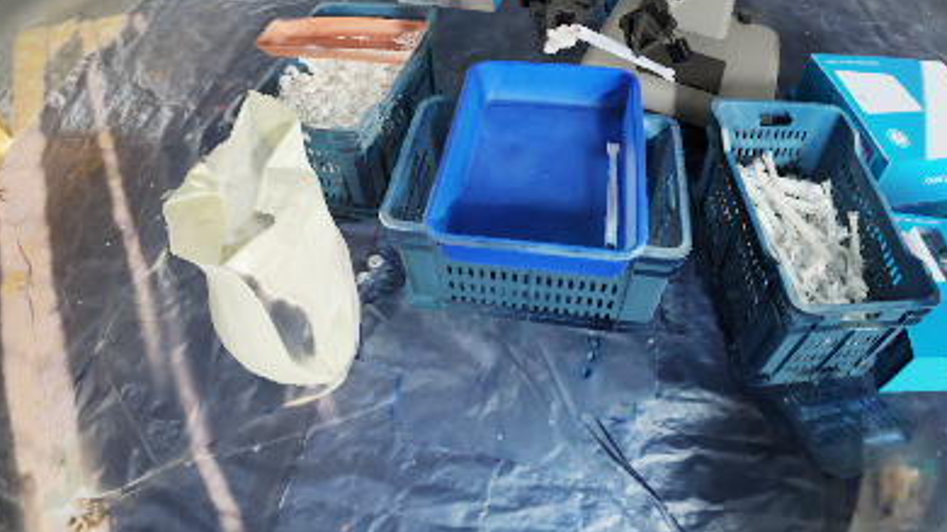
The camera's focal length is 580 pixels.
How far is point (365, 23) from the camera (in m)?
1.305
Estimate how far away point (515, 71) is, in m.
1.049
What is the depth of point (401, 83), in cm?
124.3
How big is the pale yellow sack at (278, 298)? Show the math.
Real size ≈ 46.6 cm
Edges: (219, 145), (311, 383)
Size in the image = √((311 - 219)² + (383 - 145)²) = 255 px
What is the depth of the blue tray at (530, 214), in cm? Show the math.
Real size ≈ 32.3 cm
Edges: (442, 155), (645, 175)
Size in the image = √((645 - 442)² + (175 - 155)²) = 204 px
Depth = focal length × real size / size in the image = 580 × 32.3 / 204 = 91.8 cm
